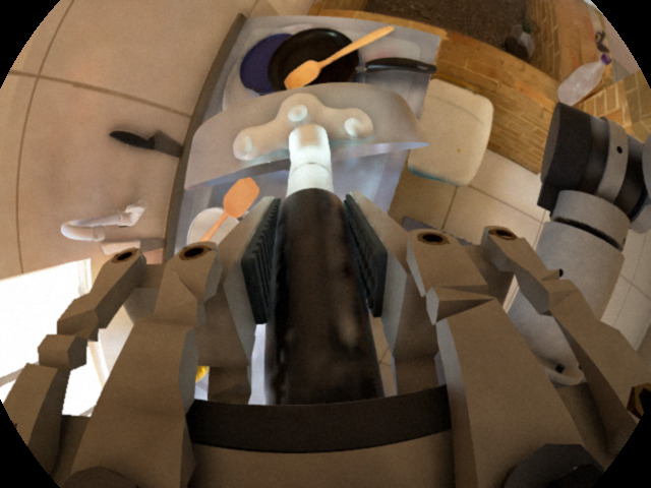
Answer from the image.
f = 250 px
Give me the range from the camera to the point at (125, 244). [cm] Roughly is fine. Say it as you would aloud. Forty-six centimetres
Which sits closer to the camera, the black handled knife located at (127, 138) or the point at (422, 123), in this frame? The black handled knife located at (127, 138)
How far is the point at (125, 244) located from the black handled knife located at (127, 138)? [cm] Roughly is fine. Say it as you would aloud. Twenty-five centimetres
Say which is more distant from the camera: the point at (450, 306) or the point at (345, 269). The point at (345, 269)
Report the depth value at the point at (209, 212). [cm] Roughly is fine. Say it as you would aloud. Fifty-three centimetres
